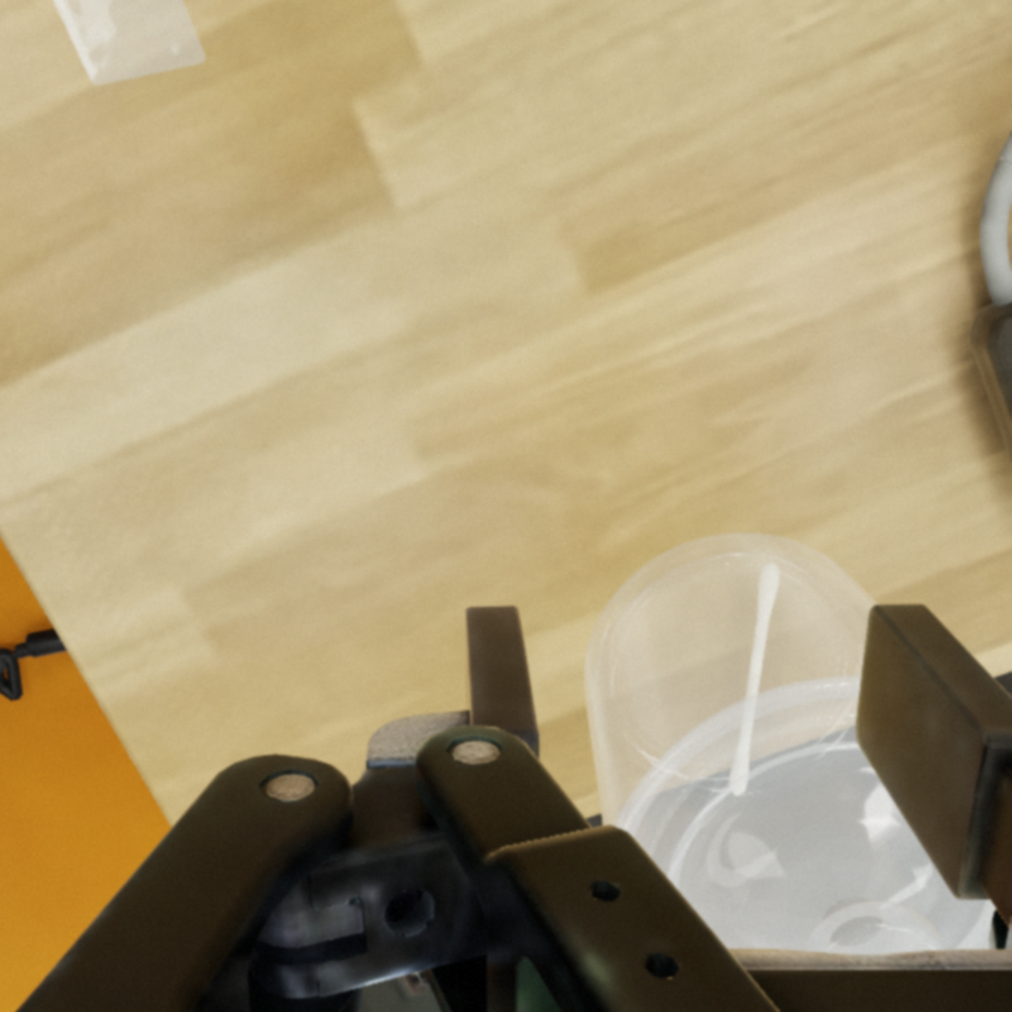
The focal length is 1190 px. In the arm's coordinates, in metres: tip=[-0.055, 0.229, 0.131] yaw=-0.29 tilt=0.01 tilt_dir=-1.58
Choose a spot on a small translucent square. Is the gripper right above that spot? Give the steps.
Small translucent square: at (140, 33)
Going straight down, the gripper lands at: (579, 402)
Error right in the picture ≈ -0.103 m
Error up in the picture ≈ 0.087 m
Picture right, in the arm's axes = (cos(yaw), sin(yaw)) = (cos(-0.29), sin(-0.29)) = (0.958, -0.286)
Picture up, in the arm's axes = (-sin(yaw), cos(yaw)) = (0.286, 0.958)
Move = error right · picture right + error up · picture up = -0.103 · (0.958, -0.286) + 0.087 · (0.286, 0.958) = (-0.074, 0.113) m
Goal = tip + move = (-0.055, 0.229) + (-0.074, 0.113) = (-0.129, 0.342) m
Length of the move = √((-0.074)² + 0.113²) = 0.135 m
Lined up (within 0.02 m)? 0.135 ≥ 0.02, so no
